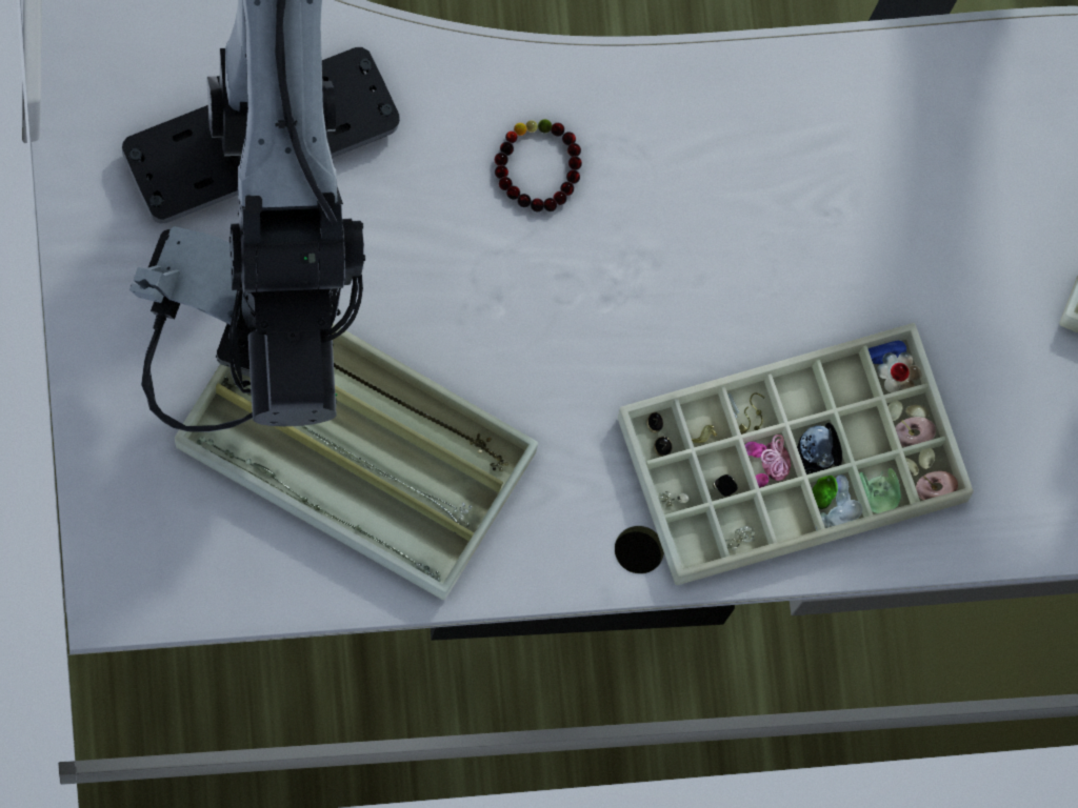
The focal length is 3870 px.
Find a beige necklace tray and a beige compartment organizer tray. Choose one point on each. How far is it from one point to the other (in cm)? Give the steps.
Beige necklace tray: at (441, 463), depth: about 282.3 cm
Beige compartment organizer tray: at (795, 397), depth: about 286.5 cm
Difference in the image plane: about 26.5 cm
Depth difference = 286.5 - 282.3 = 4.2 cm
Straight-line distance = sqrt(difference in the image plane^2 + depth difference^2) = sqrt(26.5^2 + 4.2^2) = 26.8 cm
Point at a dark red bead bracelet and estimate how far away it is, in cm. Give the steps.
Pixel: (508, 146)
Opposite edges: (518, 204), (559, 123)
Apparent size = sqrt((559 - 518)^2 + (204 - 123)^2) = 91 px
Physical size: about 7.1 cm
Depth = focal length * physical size / apparent size = 3870 * 7.1 / 91 = 301.9 cm
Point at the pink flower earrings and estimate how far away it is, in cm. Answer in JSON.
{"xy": [771, 465], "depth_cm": 283.5}
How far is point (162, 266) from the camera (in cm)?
270.6
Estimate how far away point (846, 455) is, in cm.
284.2
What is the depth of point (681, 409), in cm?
285.3
